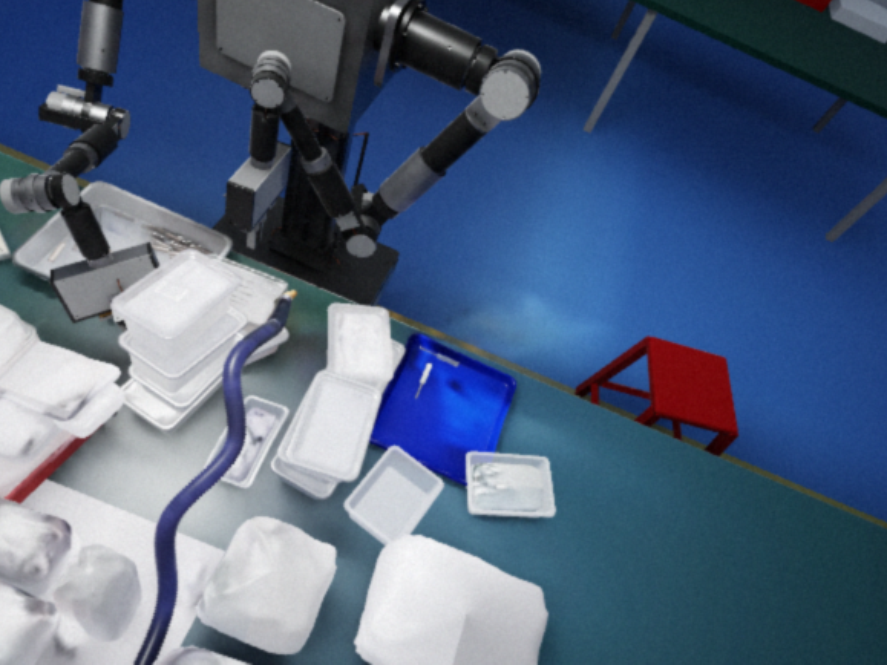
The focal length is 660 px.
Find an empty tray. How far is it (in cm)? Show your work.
Pixel: (396, 494)
Opposite edges: (367, 531), (419, 464)
Apparent size = sqrt((419 - 367)^2 + (531 - 464)^2) = 85 px
Physical size: about 14.4 cm
Depth = focal length * physical size / apparent size = 660 * 14.4 / 85 = 111.8 cm
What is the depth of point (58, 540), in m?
0.916
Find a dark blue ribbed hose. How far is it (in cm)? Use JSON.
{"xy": [169, 563], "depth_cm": 97.4}
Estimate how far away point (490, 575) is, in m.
1.075
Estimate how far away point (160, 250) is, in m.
1.337
